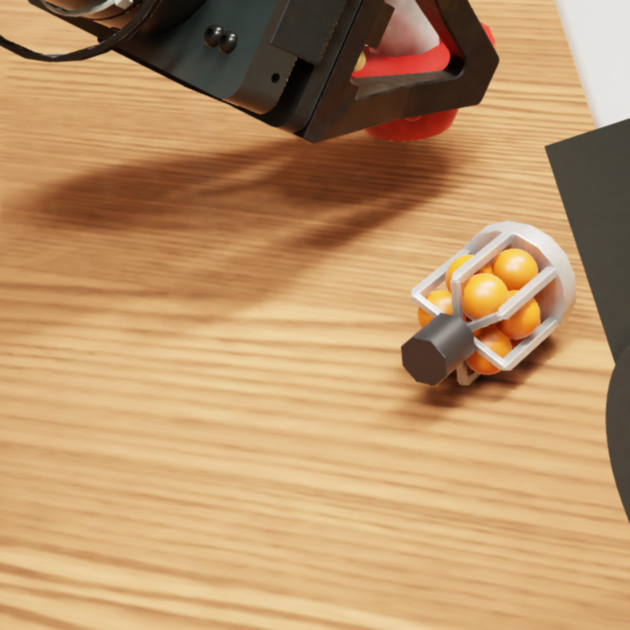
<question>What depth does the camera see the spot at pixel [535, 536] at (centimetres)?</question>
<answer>42.6</answer>
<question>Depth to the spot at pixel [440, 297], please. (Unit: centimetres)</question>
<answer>48.1</answer>
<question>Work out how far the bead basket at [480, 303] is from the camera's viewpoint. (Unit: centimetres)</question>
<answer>47.0</answer>
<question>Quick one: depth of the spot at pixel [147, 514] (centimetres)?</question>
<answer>44.7</answer>
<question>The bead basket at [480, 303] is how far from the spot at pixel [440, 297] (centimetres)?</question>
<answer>1.4</answer>
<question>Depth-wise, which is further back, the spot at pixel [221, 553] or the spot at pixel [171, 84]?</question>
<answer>spot at pixel [171, 84]</answer>
